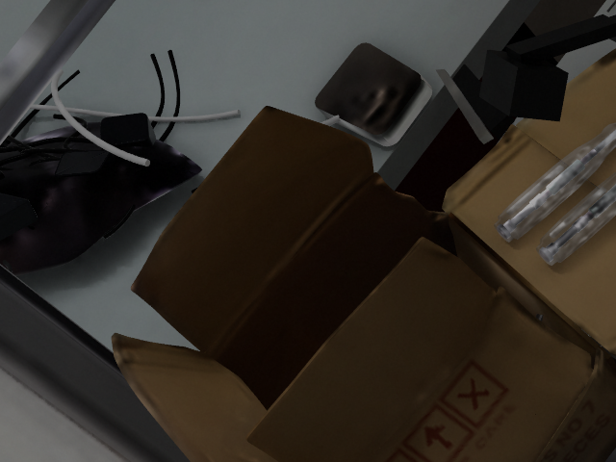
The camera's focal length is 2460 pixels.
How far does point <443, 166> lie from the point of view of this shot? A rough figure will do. approximately 1.7 m
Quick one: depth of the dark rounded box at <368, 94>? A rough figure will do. approximately 1.5 m
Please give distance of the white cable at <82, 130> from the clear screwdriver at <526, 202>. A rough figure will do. approximately 0.3 m
